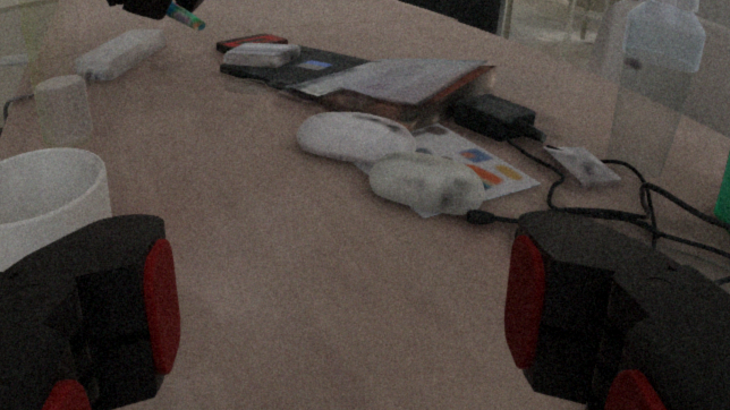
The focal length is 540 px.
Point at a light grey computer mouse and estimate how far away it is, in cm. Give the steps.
Pixel: (424, 177)
Edge pixels: (371, 168), (483, 196)
Span in pixels = √((483 − 371)² + (196 − 168)²) = 115 px
Physical span ≈ 10.0 cm
Depth = focal length × physical span ÷ span in pixels = 540 × 10.0 ÷ 115 = 47.0 cm
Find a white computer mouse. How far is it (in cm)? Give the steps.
Pixel: (372, 131)
Edge pixels: (299, 126), (415, 148)
Span in pixels = √((415 − 299)² + (148 − 126)²) = 118 px
Physical span ≈ 11.9 cm
Depth = focal length × physical span ÷ span in pixels = 540 × 11.9 ÷ 118 = 54.5 cm
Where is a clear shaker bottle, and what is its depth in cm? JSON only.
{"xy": [642, 129], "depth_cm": 49.7}
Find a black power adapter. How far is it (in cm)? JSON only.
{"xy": [503, 117], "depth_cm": 57.9}
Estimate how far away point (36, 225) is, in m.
0.22
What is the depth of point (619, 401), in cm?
7.9
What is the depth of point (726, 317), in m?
0.08
